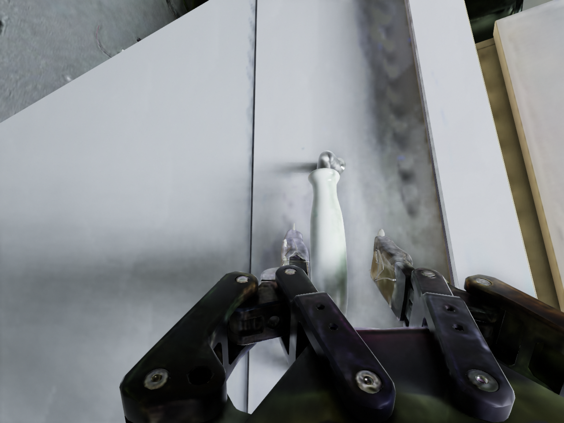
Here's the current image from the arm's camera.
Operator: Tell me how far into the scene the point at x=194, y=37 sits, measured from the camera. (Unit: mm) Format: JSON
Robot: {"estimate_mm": 338}
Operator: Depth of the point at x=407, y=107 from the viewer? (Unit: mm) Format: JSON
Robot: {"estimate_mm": 199}
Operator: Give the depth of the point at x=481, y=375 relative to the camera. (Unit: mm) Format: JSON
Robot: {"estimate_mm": 70}
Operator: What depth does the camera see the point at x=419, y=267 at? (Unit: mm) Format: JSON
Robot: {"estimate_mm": 172}
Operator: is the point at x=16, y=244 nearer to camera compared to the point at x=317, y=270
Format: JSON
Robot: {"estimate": false}
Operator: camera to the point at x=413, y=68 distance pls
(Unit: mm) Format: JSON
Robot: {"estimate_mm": 204}
